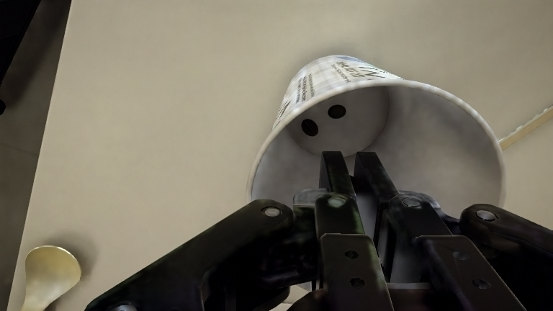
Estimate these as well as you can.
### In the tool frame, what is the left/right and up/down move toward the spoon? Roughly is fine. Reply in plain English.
In the plane normal to the approach direction, the tool must move to align with the spoon by 7 in to the left and 5 in down.

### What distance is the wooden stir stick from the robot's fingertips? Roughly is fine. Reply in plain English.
The wooden stir stick lies roughly 6 in from the fingertips.

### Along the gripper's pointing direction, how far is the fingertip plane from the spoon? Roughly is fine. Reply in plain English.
Along where the gripper points, the separation between its tips and the spoon is 4 in.

